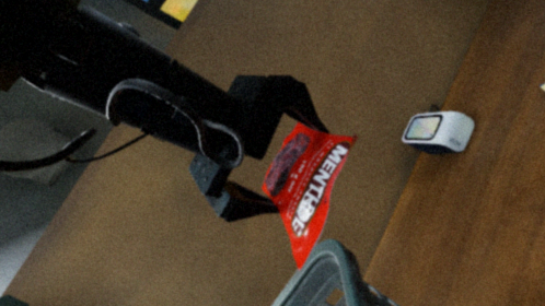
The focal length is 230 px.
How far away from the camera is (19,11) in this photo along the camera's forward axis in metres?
0.117

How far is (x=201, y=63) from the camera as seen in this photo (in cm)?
63.7

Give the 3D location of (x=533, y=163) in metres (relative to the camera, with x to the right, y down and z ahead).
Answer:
(0.424, 0.017, 0.367)

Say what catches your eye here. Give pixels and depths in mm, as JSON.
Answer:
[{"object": "red candy bag", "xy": [287, 183], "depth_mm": 225}, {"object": "grey plastic basket", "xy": [327, 277], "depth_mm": 266}]

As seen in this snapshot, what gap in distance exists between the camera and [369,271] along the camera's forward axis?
2.004 feet

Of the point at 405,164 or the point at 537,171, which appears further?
the point at 405,164

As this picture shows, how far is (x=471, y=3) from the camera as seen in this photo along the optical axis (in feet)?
2.401

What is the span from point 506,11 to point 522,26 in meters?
0.133

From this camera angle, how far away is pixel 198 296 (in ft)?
1.914

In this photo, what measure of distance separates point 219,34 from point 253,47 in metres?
0.098

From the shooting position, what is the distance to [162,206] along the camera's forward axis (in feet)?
1.954

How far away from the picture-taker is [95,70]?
5.04 inches

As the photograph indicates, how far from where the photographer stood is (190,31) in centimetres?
64.3

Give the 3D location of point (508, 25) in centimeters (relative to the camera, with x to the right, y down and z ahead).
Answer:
(61.1, -33.0, 59.2)

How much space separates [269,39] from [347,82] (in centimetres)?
25.2

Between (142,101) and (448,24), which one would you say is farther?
(448,24)

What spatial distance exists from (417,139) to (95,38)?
2.093ft

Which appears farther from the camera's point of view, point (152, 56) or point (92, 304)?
point (92, 304)
